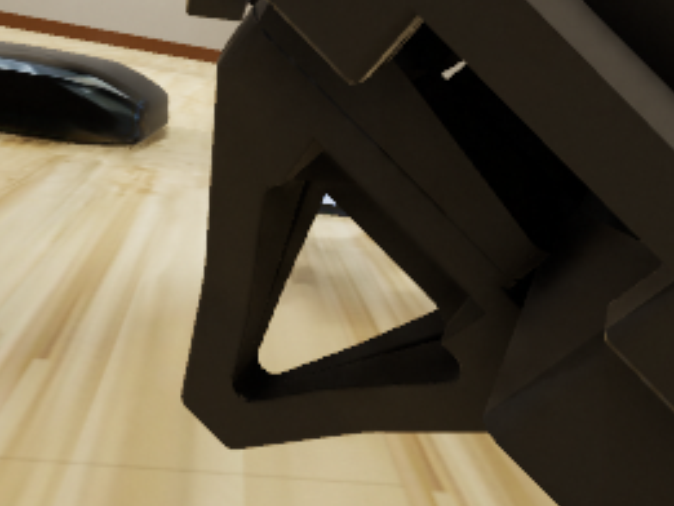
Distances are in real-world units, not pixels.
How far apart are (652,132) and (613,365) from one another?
19 mm

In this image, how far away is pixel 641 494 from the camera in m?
0.062

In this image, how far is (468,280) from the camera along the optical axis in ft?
0.295

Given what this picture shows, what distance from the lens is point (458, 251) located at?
89mm

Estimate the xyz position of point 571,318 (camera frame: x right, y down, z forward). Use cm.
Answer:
(2.1, 0.6, 6.8)

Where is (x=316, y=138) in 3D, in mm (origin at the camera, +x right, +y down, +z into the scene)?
(-2, -14, 91)

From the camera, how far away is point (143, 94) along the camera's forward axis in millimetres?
1073

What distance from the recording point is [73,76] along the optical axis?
93.4 centimetres

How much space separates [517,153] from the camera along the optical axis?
0.352 ft

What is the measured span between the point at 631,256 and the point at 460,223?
2.3cm

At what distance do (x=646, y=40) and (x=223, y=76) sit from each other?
0.162ft

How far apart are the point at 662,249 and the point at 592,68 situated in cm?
1.4

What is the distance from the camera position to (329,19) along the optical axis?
0.182 feet

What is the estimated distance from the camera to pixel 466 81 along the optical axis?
0.110 metres

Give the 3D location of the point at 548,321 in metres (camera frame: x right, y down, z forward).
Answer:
(0.021, 0.007, 0.073)

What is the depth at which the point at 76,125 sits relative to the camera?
3.060 feet

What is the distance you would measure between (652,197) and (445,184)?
37mm
